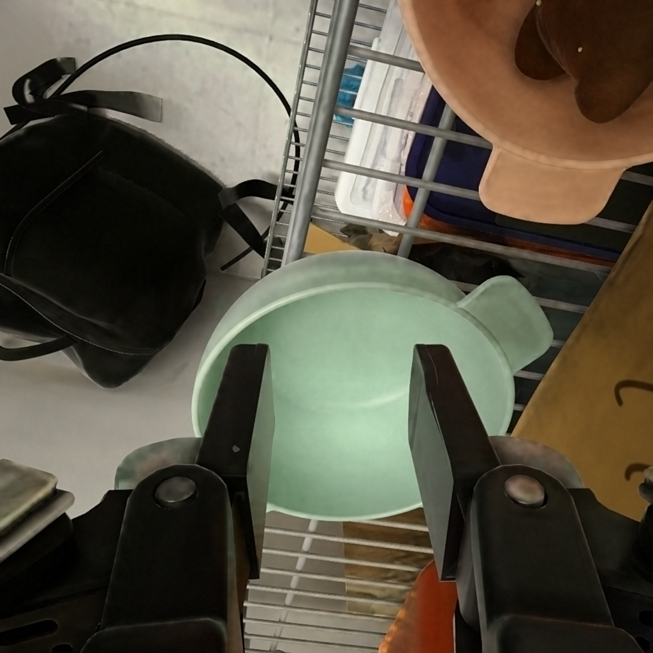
**Range to the point at [31, 363]? Answer in a sentence.**
That's 79.7 cm.

**The point at [31, 363] and the point at [490, 483]: distance? Tell me briefly.**
Close to 83.7 cm.

**Estimate the camera's range to the point at [490, 483]. Answer in a sentence.**
It's roughly 7.2 cm from the lens.

**Depth reading at the point at [410, 615]? Tell me briefly.**
34.8 cm or so.

**Which of the two, the point at [505, 2] or the point at [106, 345], is further from the camera? Tell me briefly.**
The point at [106, 345], by depth.

**Please give distance of the point at [106, 345] from the point at [410, 615]. Tell me briefly.**
roughly 47.0 cm

**Less than 4 cm from the camera: is that where the point at [168, 560] is? (yes/no)**
No

